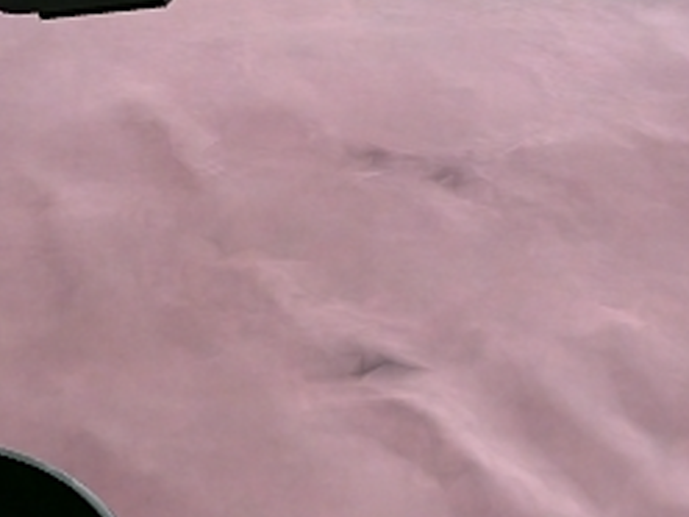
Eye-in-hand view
In this image, the depth of point column 143, row 504 is roughly 331 millimeters.
Of point column 682, row 81 and point column 129, row 346, the more distant from the viewpoint is point column 682, row 81.
Of the two, point column 131, row 81 and point column 345, row 212, the farther is point column 131, row 81.
From where the picture was taken, point column 640, row 62 is about 545 millimeters away.
Seen from the camera, point column 598, row 104 lies at a depth of 513 millimeters.
A straight line from point column 598, row 104 to point column 640, row 62 would be 42 millimeters long.
